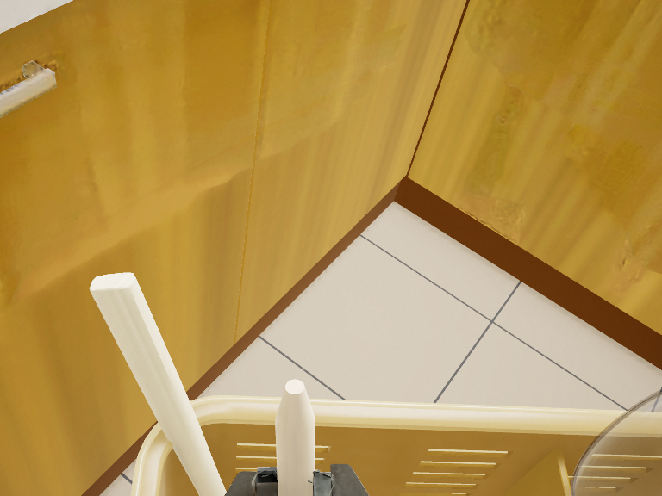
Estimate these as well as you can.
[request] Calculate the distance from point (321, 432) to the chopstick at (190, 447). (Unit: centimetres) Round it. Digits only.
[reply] 3
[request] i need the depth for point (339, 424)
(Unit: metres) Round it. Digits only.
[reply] 0.16
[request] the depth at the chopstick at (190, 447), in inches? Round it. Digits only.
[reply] 6
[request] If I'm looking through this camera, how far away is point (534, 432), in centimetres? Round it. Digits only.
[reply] 16
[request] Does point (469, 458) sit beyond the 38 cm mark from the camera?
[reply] Nope
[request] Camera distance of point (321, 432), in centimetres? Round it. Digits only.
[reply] 16
